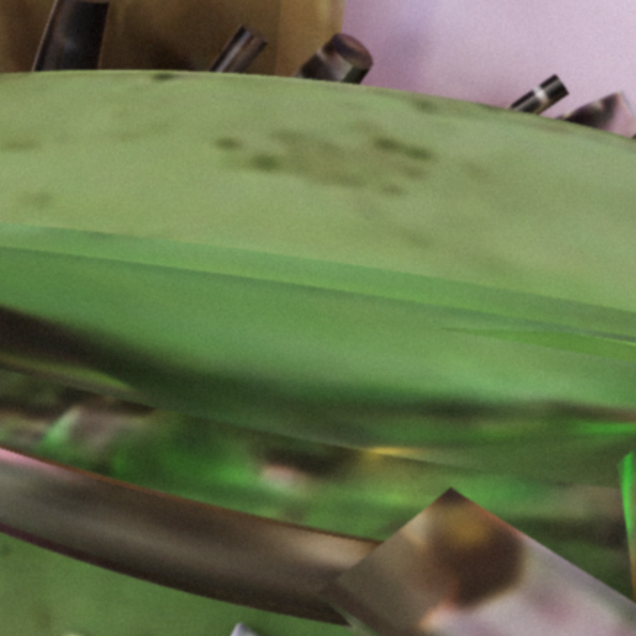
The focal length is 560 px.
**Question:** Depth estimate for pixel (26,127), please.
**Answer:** Around 90 millimeters.

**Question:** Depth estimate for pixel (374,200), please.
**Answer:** Around 85 millimeters.

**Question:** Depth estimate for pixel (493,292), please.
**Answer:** Around 74 millimeters.

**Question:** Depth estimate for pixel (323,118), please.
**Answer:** Around 95 millimeters.

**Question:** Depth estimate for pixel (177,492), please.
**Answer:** Around 150 millimeters.

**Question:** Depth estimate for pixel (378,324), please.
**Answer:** Around 80 millimeters.

